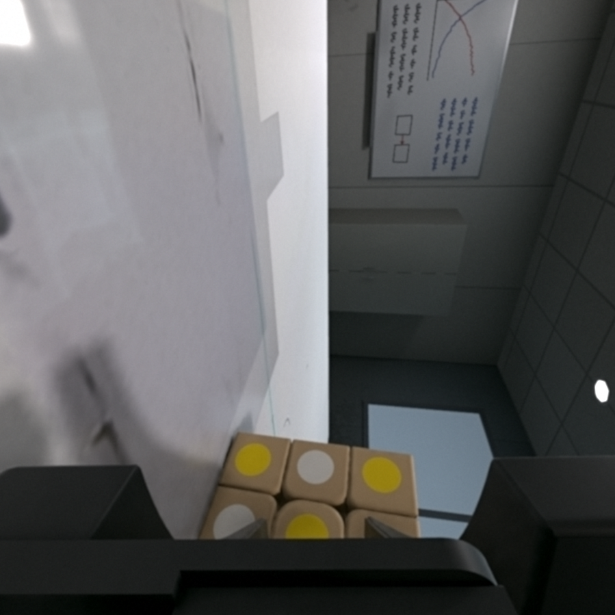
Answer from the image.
Between pixel x=323, y=469 and pixel x=241, y=344, what's the distance?
Options: 3.9 cm | 7.4 cm
Answer: 7.4 cm
Check: pixel x=401, y=594 nearer than 2 cm to camera?
Options: No | Yes
Answer: No
Identify the one closer to the camera: pixel x=323, y=469 or pixel x=81, y=352.
Options: pixel x=323, y=469 | pixel x=81, y=352
Answer: pixel x=81, y=352
